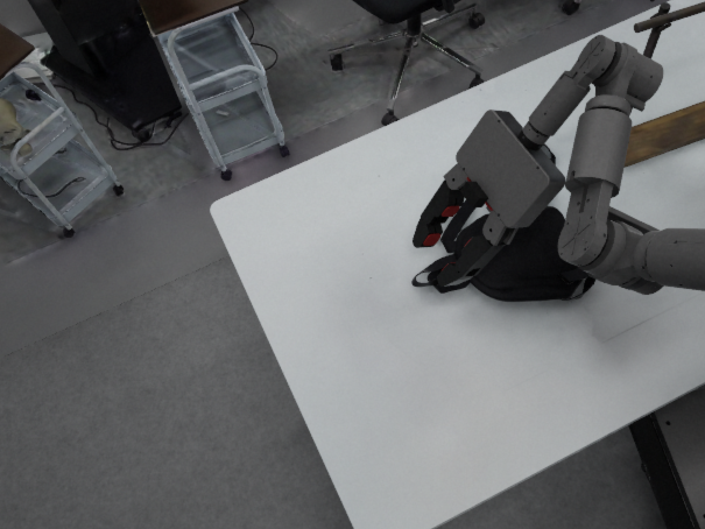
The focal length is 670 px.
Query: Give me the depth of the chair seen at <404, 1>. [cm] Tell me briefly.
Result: Somewhere near 201 cm.
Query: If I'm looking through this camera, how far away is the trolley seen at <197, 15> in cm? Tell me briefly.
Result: Close to 184 cm.
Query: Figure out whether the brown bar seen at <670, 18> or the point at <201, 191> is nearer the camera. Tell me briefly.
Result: The brown bar seen at <670, 18> is in front.
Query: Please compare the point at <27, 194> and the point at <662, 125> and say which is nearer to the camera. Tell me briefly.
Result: The point at <662, 125>, it seems.
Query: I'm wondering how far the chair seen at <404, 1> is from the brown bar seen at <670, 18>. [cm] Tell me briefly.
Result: 107 cm
